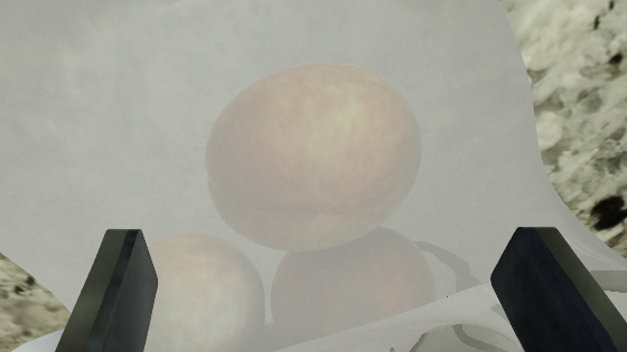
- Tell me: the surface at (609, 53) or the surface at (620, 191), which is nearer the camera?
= surface at (609, 53)
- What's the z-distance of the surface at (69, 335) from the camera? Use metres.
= 0.063
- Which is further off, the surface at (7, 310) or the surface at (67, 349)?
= surface at (7, 310)
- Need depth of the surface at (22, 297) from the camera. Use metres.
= 0.188
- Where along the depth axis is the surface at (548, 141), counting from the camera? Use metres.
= 0.175
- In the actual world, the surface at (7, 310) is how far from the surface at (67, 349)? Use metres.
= 0.183
